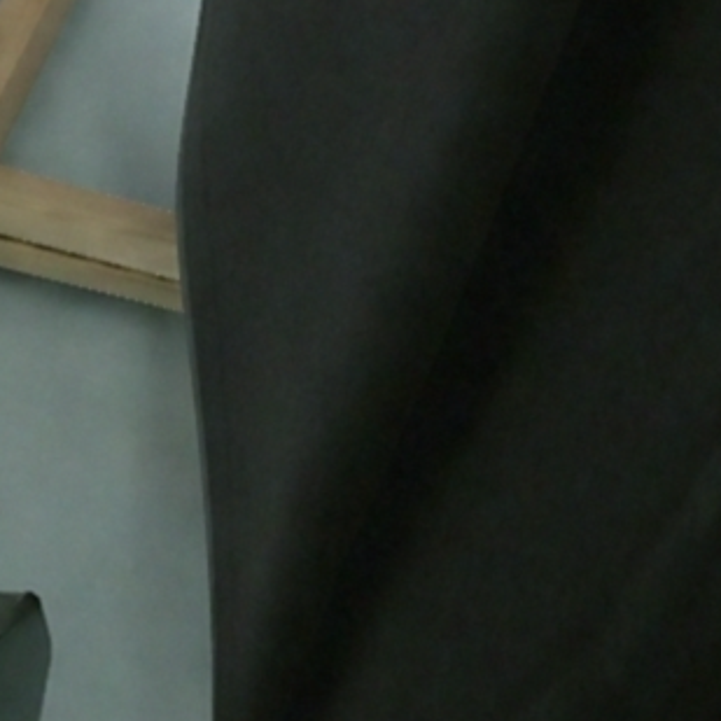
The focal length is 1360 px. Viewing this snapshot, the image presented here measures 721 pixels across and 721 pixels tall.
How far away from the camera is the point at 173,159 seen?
430 mm

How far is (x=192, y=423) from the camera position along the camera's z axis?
1.214 feet

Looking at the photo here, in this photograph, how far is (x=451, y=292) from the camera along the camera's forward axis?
79mm

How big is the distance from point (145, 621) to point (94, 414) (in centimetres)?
6.3

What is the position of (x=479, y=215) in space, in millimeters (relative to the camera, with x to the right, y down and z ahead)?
(7, -8, 76)

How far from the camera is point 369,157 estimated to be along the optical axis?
3.91 inches

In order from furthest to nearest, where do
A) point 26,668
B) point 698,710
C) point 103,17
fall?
point 103,17, point 26,668, point 698,710

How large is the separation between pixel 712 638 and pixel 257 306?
3.33 inches

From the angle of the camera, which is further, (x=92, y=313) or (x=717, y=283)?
(x=92, y=313)

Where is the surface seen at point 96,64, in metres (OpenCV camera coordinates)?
(-0.084, -0.094, 0.449)

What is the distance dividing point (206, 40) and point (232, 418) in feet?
0.217

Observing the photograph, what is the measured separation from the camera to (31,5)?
0.415 m

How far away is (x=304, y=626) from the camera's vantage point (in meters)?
0.100

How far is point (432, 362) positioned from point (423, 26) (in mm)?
24

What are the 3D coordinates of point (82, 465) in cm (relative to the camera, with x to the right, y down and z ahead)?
(-7.2, 2.7, 35.4)

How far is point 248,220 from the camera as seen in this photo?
0.454 ft

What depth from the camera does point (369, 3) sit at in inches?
4.34

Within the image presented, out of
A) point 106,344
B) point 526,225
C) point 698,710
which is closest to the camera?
point 698,710

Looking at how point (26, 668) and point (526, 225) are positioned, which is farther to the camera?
point (26, 668)

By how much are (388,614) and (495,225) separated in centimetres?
3.0

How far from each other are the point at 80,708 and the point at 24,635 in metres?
0.186

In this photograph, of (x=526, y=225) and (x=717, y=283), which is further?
(x=526, y=225)

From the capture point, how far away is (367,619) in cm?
9.7
